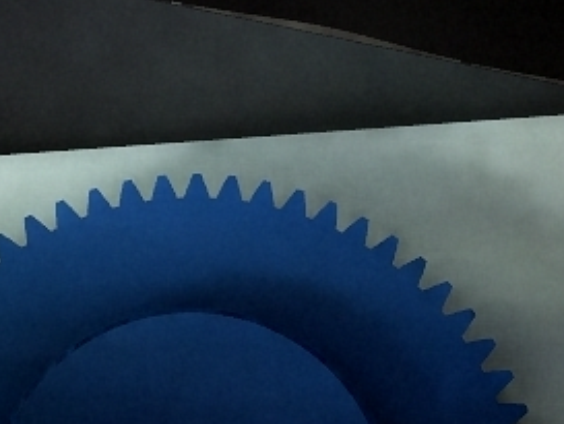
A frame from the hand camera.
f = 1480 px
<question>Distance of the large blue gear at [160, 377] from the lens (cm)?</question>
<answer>roughly 12.2cm</answer>
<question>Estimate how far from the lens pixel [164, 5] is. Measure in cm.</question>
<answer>roughly 17.5cm</answer>
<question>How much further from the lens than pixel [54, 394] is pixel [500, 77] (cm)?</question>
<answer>roughly 5.3cm</answer>
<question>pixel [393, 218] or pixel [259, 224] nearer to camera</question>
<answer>pixel [259, 224]</answer>
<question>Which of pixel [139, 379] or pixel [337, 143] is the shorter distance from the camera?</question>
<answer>pixel [139, 379]</answer>
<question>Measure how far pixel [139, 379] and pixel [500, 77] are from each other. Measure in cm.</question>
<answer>roughly 7.0cm</answer>
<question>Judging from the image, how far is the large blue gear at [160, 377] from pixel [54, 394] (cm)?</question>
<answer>roughly 0.9cm</answer>
